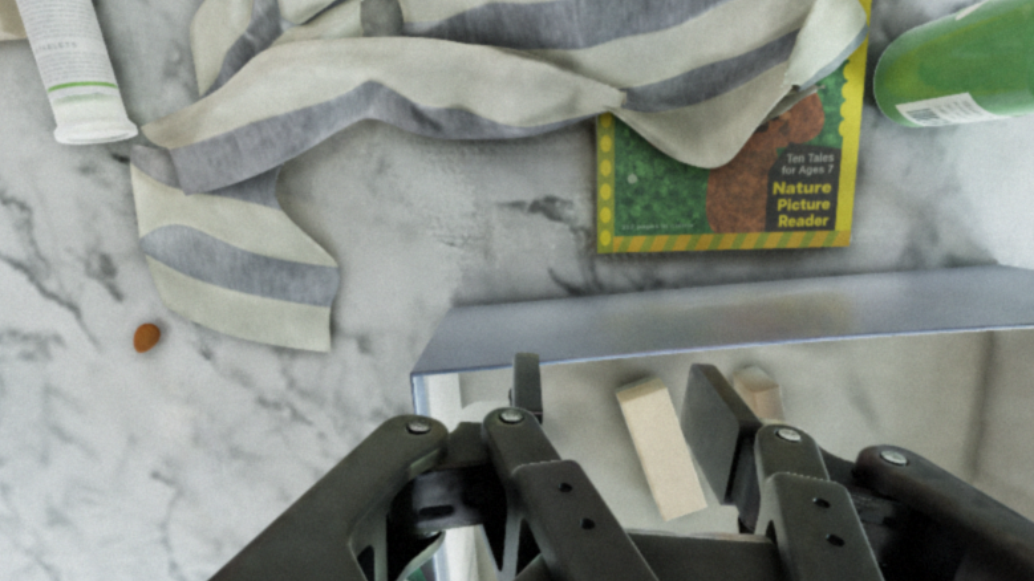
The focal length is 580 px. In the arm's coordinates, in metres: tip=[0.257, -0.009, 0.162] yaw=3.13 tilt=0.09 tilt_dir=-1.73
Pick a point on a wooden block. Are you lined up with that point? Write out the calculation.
Wooden block: at (682, 494)
Spot straight below the gripper: (561, 286)
Error right in the picture ~ 0.072 m
Error up in the picture ~ -0.103 m
Picture right, in the arm's axes = (cos(yaw), sin(yaw)) = (cos(3.13), sin(3.13)) = (-1.000, 0.012)
Picture up, in the arm's axes = (-sin(yaw), cos(yaw)) = (-0.012, -1.000)
Move = error right * picture right + error up * picture up = 0.072 * (-1.000, 0.012) + (-0.103) * (-0.012, -1.000) = (-0.071, 0.104) m
New position = tip + move = (0.257, -0.009) + (-0.071, 0.104) = (0.186, 0.095) m
Length of the move = sqrt((-0.071)**2 + 0.104**2) = 0.126 m
Lined up (within 0.02 m)? 0.126 >= 0.02, so no
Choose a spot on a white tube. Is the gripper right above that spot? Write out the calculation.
White tube: at (73, 23)
Spot straight below the gripper: (561, 286)
Error right in the picture ~ -0.232 m
Error up in the picture ~ 0.109 m
Picture right, in the arm's axes = (cos(yaw), sin(yaw)) = (cos(3.13), sin(3.13)) = (-1.000, 0.012)
Picture up, in the arm's axes = (-sin(yaw), cos(yaw)) = (-0.012, -1.000)
Move = error right * picture right + error up * picture up = -0.232 * (-1.000, 0.012) + 0.109 * (-0.012, -1.000) = (0.231, -0.112) m
New position = tip + move = (0.257, -0.009) + (0.231, -0.112) = (0.488, -0.121) m
Length of the move = sqrt(0.231**2 + (-0.112)**2) = 0.257 m
Lined up (within 0.02 m)? 0.257 >= 0.02, so no
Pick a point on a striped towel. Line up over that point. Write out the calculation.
Striped towel: at (694, 61)
Spot straight below the gripper: (561, 286)
Error right in the picture ~ 0.047 m
Error up in the picture ~ 0.113 m
Picture right, in the arm's axes = (cos(yaw), sin(yaw)) = (cos(3.13), sin(3.13)) = (-1.000, 0.012)
Picture up, in the arm's axes = (-sin(yaw), cos(yaw)) = (-0.012, -1.000)
Move = error right * picture right + error up * picture up = 0.047 * (-1.000, 0.012) + 0.113 * (-0.012, -1.000) = (-0.048, -0.112) m
New position = tip + move = (0.257, -0.009) + (-0.048, -0.112) = (0.209, -0.121) m
Length of the move = sqrt((-0.048)**2 + (-0.112)**2) = 0.122 m
Already lined up (within 0.02 m)? 0.122 >= 0.02, so no
